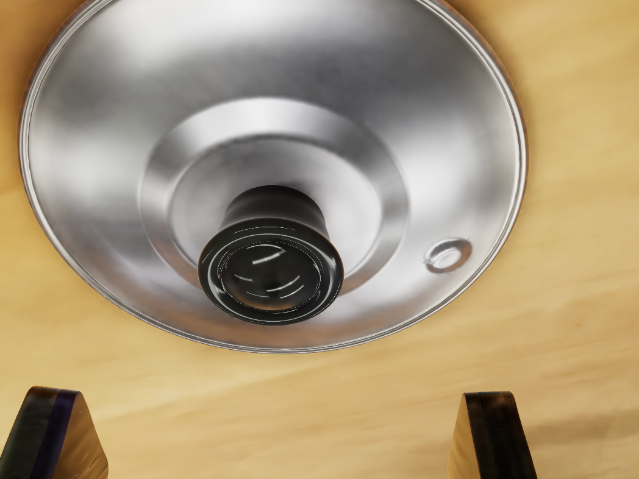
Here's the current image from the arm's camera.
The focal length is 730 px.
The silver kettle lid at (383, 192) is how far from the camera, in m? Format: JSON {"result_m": 0.132}
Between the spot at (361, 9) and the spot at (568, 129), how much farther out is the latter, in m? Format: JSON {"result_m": 0.024}
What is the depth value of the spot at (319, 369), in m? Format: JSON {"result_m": 0.188}
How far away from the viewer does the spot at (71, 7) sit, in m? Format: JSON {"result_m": 0.123}
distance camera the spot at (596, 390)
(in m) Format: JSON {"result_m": 0.195}
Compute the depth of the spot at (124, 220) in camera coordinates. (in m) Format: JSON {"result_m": 0.139}
